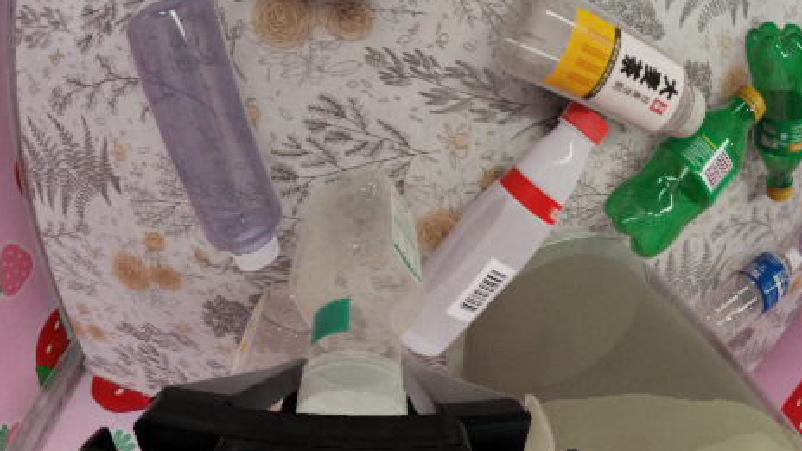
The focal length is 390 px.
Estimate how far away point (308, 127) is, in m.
0.24
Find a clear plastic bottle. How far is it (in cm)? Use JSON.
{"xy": [348, 253], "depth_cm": 16.7}
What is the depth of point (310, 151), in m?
0.25
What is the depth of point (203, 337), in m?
0.34
